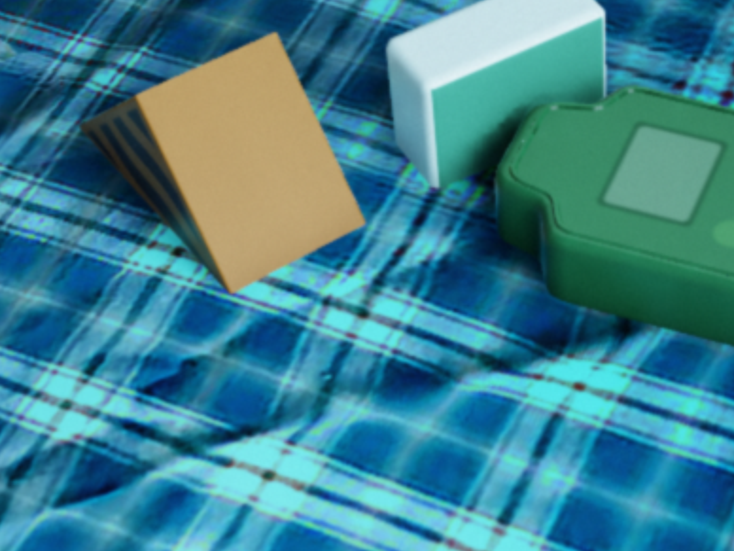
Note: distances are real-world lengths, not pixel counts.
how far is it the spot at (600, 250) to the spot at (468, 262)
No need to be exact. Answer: 3 centimeters.
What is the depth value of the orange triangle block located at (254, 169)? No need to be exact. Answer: 42 centimeters.
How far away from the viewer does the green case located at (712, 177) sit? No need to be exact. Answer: 41 centimeters.
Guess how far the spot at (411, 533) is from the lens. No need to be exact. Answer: 38 centimeters.
